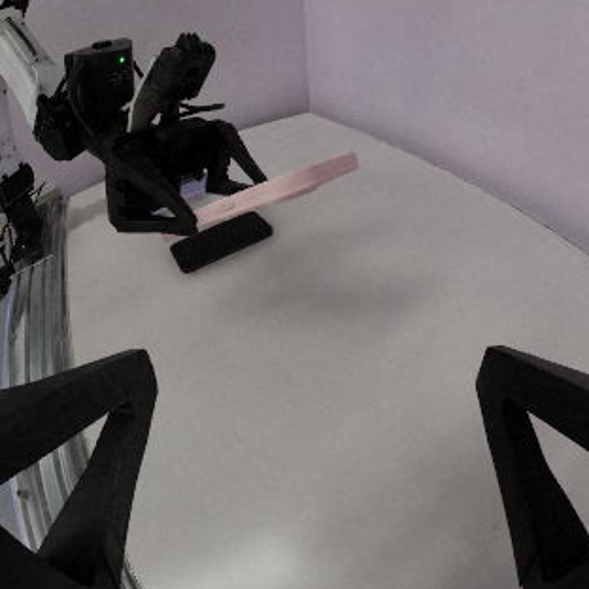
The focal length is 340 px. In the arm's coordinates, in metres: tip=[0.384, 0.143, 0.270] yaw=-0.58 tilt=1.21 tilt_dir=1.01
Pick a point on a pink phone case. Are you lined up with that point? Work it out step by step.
Pink phone case: at (342, 165)
Where the gripper would land if lowered vertically: (329, 497)
Error right in the picture ~ 0.014 m
Error up in the picture ~ 0.134 m
Picture right, in the arm's axes = (cos(yaw), sin(yaw)) = (cos(-0.58), sin(-0.58)) = (0.836, -0.548)
Picture up, in the arm's axes = (-sin(yaw), cos(yaw)) = (0.548, 0.836)
Move = error right * picture right + error up * picture up = 0.014 * (0.836, -0.548) + 0.134 * (0.548, 0.836) = (0.085, 0.104) m
Goal = tip + move = (0.384, 0.143) + (0.085, 0.104) = (0.469, 0.247) m
Distance to move = sqrt(0.085**2 + 0.104**2) = 0.134 m
Lined up (within 0.02 m)? 0.134 >= 0.02, so no
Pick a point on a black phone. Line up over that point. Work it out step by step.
Black phone: at (221, 240)
Where the gripper would land if lowered vertically: (329, 497)
Error right in the picture ~ -0.145 m
Error up in the picture ~ 0.328 m
Picture right, in the arm's axes = (cos(yaw), sin(yaw)) = (cos(-0.58), sin(-0.58)) = (0.836, -0.548)
Picture up, in the arm's axes = (-sin(yaw), cos(yaw)) = (0.548, 0.836)
Move = error right * picture right + error up * picture up = -0.145 * (0.836, -0.548) + 0.328 * (0.548, 0.836) = (0.059, 0.354) m
Goal = tip + move = (0.384, 0.143) + (0.059, 0.354) = (0.443, 0.497) m
Distance to move = sqrt(0.059**2 + 0.354**2) = 0.359 m
Lined up before moving (within 0.02 m)? 0.359 >= 0.02, so no
